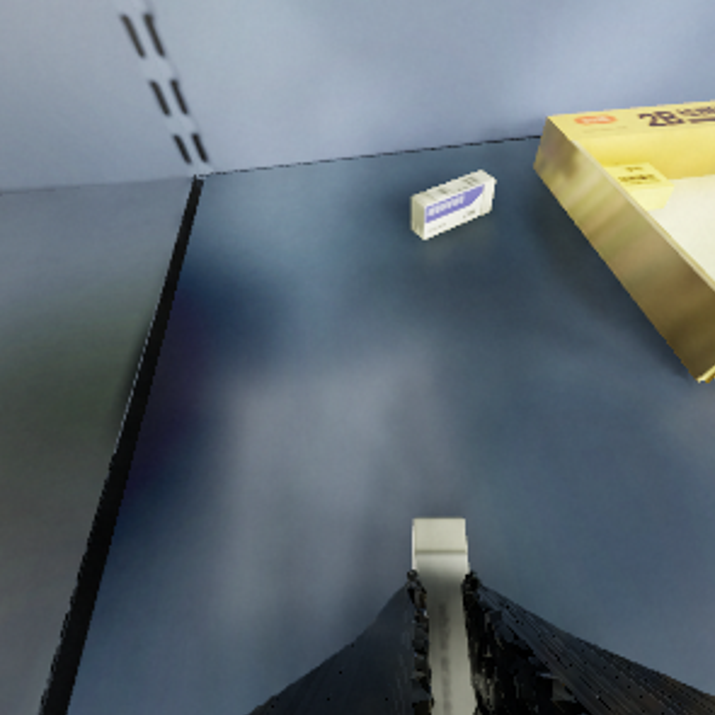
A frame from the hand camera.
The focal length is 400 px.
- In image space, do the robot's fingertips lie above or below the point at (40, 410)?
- Below
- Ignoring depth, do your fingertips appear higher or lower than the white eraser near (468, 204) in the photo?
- Lower
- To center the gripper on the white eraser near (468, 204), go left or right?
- Right
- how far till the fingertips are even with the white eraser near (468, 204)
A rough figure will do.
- 12cm
